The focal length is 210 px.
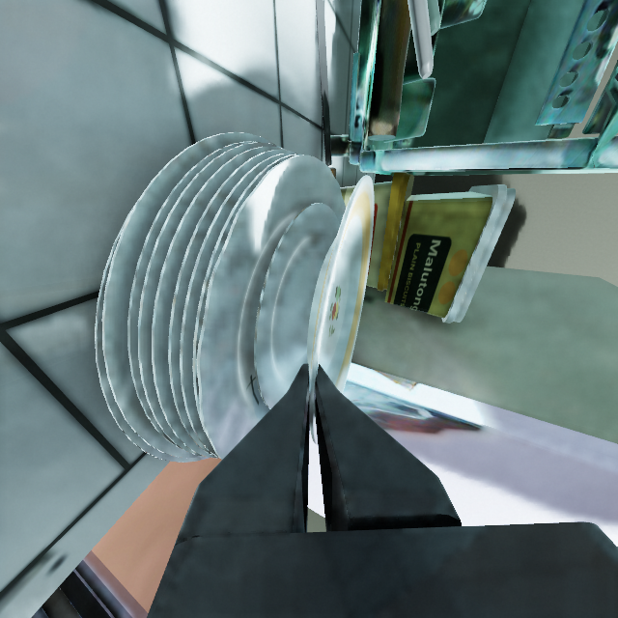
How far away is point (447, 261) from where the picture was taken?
31.9cm

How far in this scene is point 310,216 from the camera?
0.149 meters

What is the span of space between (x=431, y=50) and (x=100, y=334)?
29.7 centimetres

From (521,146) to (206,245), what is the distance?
32.7 cm

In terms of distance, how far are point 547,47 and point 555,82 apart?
152 millimetres

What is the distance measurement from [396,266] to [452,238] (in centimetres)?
8.4

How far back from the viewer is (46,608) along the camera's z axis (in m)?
0.290

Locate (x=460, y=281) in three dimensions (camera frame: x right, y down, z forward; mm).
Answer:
(231, -42, 322)

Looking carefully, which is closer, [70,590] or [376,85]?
[376,85]

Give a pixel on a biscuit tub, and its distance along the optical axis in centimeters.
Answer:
(444, 253), 31.6 centimeters

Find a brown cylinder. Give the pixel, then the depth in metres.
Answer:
(388,105), 0.261 metres

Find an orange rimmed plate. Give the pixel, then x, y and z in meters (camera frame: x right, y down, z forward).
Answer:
[335,292], at (0.022, -0.014, 0.175)

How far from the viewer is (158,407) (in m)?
0.097

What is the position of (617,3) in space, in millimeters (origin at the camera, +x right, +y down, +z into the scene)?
(246, -243, 168)

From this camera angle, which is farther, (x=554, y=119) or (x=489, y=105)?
(x=489, y=105)

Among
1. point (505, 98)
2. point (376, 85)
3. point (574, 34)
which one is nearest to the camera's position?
point (574, 34)

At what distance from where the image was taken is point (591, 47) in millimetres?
181

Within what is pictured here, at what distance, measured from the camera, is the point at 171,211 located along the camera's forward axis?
86mm

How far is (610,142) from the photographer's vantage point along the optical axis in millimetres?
195

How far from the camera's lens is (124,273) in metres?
0.083
